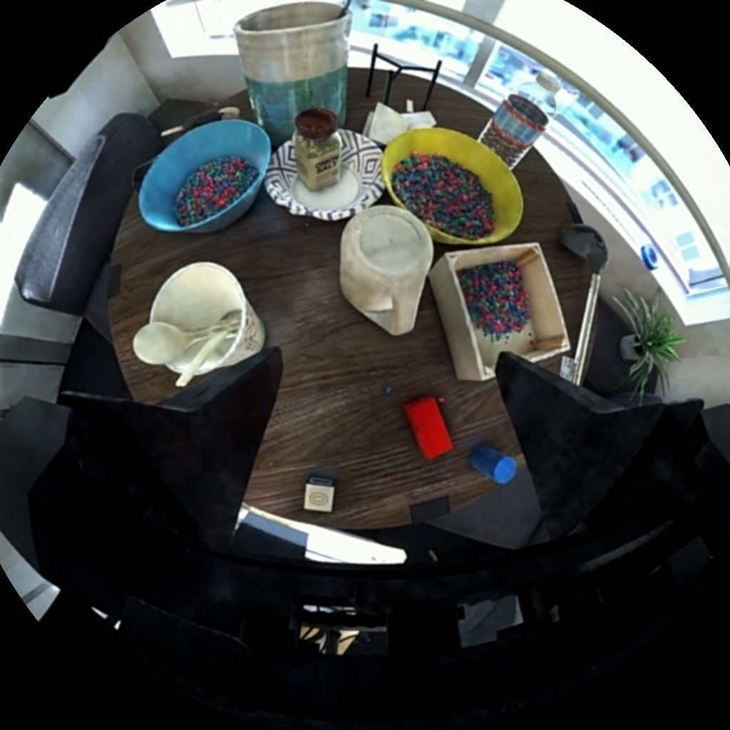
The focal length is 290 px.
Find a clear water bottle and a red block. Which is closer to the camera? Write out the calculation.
Clear water bottle: pixel (522, 112), depth ≈ 19.4 cm
Red block: pixel (436, 442), depth ≈ 28.8 cm
Depths: 19.4 < 28.8
Closer: clear water bottle
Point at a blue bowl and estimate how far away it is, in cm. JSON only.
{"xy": [182, 199], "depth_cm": 28.5}
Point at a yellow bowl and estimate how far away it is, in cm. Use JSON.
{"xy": [460, 177], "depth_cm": 31.5}
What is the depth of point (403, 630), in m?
0.030
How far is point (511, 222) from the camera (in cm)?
27.6
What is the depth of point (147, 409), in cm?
4.2
